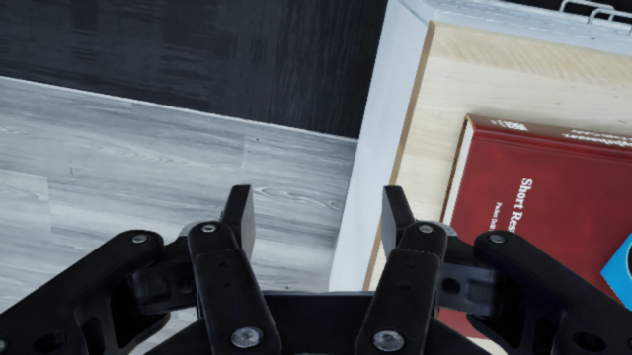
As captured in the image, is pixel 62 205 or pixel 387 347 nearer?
pixel 387 347

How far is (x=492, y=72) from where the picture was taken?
0.408 meters

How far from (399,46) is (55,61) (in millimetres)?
964

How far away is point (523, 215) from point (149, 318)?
34.7 cm

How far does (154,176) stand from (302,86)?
19.58 inches

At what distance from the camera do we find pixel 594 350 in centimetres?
9.8

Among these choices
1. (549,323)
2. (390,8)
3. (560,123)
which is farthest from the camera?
(390,8)

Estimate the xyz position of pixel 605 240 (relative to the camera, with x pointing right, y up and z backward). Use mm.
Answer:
(238, -52, -418)

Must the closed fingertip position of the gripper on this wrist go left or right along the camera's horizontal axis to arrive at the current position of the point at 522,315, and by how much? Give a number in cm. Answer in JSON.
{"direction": "right", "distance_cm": 5.5}

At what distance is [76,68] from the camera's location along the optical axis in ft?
4.353

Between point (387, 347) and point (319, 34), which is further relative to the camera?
point (319, 34)

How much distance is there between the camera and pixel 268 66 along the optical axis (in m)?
1.295

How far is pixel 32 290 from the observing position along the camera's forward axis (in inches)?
64.00

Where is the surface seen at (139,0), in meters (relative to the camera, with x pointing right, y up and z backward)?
(-0.433, 0.435, -1.249)

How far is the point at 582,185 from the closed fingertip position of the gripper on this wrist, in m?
0.294

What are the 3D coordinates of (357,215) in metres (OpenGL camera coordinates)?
(0.080, -0.073, -0.975)

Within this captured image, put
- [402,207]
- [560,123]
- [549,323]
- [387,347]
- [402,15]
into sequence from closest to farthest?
[387,347], [549,323], [402,207], [560,123], [402,15]

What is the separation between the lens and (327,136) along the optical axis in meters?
1.357

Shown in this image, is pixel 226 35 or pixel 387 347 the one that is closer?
pixel 387 347

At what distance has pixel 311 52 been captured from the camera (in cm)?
127.4

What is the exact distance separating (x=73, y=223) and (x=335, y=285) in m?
0.839

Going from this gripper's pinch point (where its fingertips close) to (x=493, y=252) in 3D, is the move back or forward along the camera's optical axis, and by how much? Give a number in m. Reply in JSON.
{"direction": "back", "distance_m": 0.060}

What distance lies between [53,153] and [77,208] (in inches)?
6.94

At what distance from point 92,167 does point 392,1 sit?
3.106ft

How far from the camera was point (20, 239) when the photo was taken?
1.550 meters

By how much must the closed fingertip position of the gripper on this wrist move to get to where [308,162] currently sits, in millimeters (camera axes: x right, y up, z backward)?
(-21, 53, -1199)

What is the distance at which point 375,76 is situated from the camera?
109.5 centimetres
